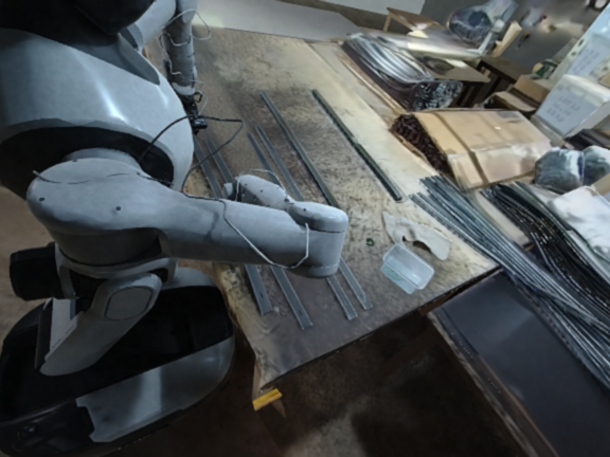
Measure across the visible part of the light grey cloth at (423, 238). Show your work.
True size ≈ 29.3 cm
Edge pixels: (385, 224), (449, 248)
Size in the image = √((449 - 385)² + (248 - 224)²) = 68 px
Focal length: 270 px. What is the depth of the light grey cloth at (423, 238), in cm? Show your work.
Distance from the camera = focal length × true size / size in the image = 270 × 29.3 / 68 = 116.3 cm
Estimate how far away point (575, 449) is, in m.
0.787
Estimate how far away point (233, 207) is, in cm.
38.4
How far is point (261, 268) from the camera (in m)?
0.885
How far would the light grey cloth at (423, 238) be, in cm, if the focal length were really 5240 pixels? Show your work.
Distance from the camera = focal length × true size / size in the image = 5240 × 29.3 / 68 = 2257.8 cm
